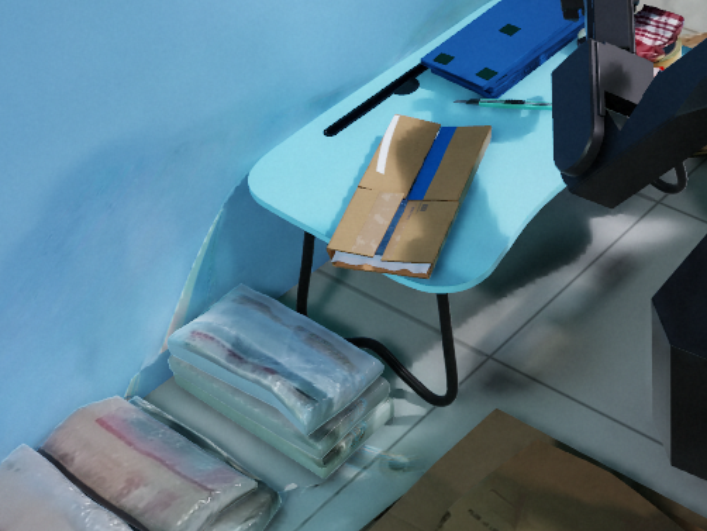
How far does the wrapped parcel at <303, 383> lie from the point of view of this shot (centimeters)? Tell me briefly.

It's about 235 centimeters away.

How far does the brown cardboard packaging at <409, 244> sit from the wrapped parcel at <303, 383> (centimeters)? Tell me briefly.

About 23 centimeters, straight-line.

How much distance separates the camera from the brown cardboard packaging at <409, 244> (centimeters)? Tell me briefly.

Depth: 229 centimeters.

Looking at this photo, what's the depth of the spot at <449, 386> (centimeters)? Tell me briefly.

Estimated at 241 centimeters.

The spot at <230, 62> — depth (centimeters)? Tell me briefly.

Its depth is about 239 centimeters.

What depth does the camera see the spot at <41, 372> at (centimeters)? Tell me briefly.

237 centimeters.

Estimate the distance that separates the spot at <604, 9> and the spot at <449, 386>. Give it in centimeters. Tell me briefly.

Close to 55 centimeters.

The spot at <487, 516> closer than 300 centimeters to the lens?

yes

